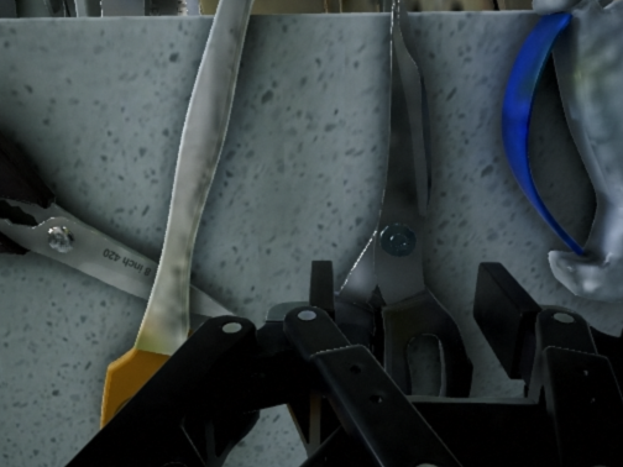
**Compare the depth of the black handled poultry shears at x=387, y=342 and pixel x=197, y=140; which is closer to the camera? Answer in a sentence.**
Between the black handled poultry shears at x=387, y=342 and pixel x=197, y=140, the one more in the foreground is pixel x=197, y=140.

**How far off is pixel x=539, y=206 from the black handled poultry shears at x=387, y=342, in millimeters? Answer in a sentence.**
Measured point to point, the black handled poultry shears at x=387, y=342 and pixel x=539, y=206 are 92 mm apart.

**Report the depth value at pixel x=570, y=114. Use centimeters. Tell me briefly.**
Pixel x=570, y=114 lies at roughly 19.9 cm from the camera.

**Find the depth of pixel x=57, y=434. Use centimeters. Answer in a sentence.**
In this image, the depth of pixel x=57, y=434 is roughly 26.8 cm.

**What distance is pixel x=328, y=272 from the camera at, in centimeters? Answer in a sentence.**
In this image, the depth of pixel x=328, y=272 is roughly 15.2 cm.

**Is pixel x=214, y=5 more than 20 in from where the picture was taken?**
No

